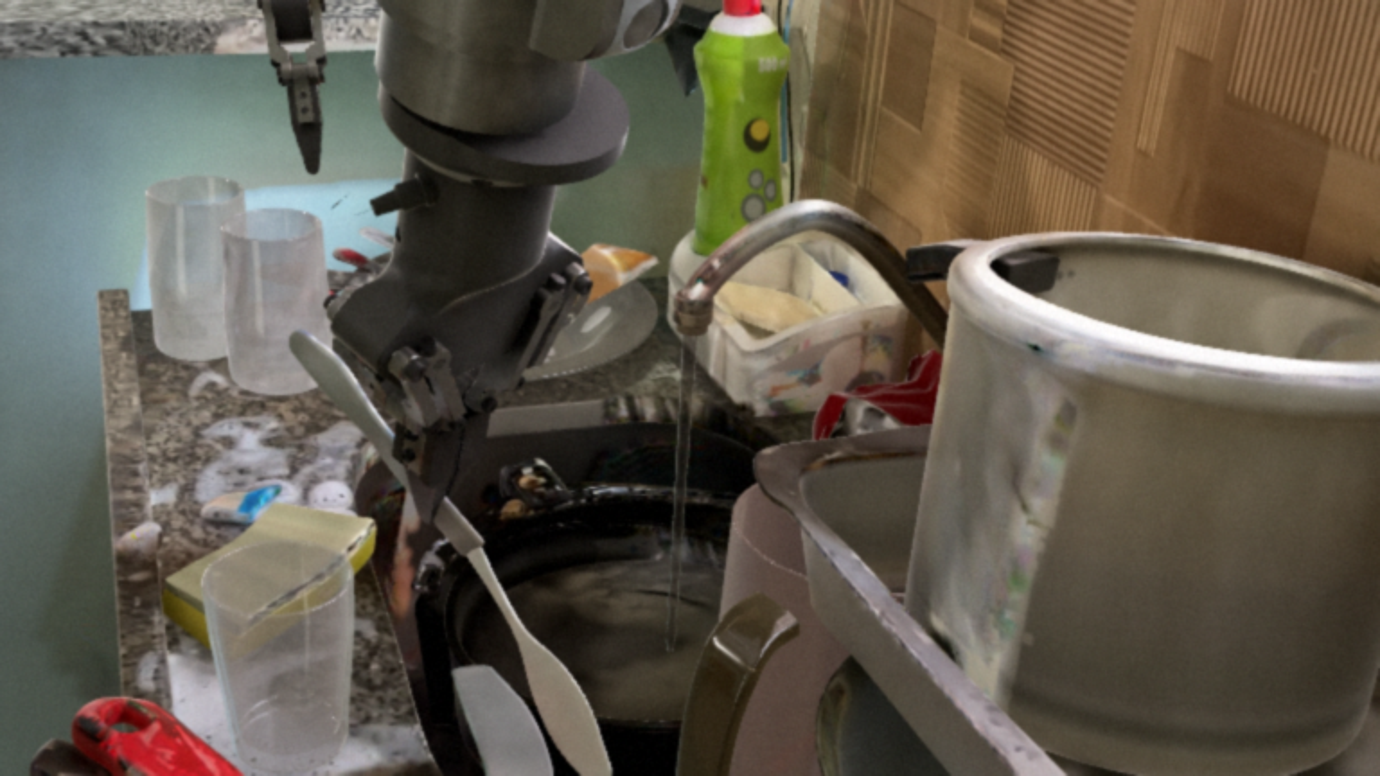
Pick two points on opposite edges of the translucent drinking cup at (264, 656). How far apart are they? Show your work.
Real size ≈ 6.2 cm
Endpoints: (214, 656), (351, 656)
Size in the image = 351 − 214 = 137 px
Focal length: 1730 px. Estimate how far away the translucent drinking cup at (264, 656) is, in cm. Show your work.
Depth = focal length × real size ÷ size in the image = 1730 × 6.2 ÷ 137 = 78.3 cm
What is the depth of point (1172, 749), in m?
0.66
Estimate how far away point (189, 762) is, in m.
0.71
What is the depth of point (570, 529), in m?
1.14
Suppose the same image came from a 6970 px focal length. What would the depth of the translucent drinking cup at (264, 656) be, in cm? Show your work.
Depth = focal length × real size ÷ size in the image = 6970 × 6.2 ÷ 137 = 315.4 cm
